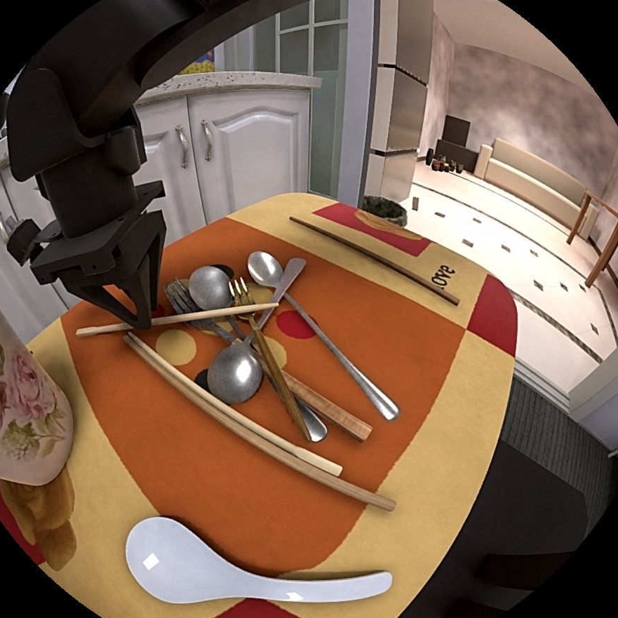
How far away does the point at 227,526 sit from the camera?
0.331 feet

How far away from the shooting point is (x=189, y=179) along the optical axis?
1.771ft

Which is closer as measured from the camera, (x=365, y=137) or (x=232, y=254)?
(x=232, y=254)

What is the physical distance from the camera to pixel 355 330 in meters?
0.207

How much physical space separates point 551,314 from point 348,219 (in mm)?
1529

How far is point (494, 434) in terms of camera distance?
0.139 metres

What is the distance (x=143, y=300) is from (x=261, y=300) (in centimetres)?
10.6

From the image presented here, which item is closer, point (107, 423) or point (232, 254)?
point (107, 423)

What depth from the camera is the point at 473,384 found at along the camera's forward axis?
0.170 metres

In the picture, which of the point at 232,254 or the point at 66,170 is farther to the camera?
the point at 232,254

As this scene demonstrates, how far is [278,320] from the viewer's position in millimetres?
211

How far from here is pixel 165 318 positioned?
192 mm

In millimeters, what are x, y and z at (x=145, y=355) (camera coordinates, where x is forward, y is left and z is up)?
(172, 131, -38)

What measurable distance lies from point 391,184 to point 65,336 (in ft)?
4.942

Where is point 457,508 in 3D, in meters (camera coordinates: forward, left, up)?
(0.106, -0.096, -0.126)

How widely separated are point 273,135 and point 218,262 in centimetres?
62.2

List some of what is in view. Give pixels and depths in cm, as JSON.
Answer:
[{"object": "white spoon", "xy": [177, 565], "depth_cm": 7.5}, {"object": "brown chopstick", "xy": [356, 490], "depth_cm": 11.6}, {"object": "pale chopstick", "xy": [212, 313], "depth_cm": 19.6}, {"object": "fork", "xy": [362, 428], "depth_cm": 14.2}, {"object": "white floral utensil holder", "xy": [36, 398], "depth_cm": 8.6}, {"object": "silver spoon", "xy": [367, 386], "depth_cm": 16.9}]

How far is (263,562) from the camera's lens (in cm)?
8.7
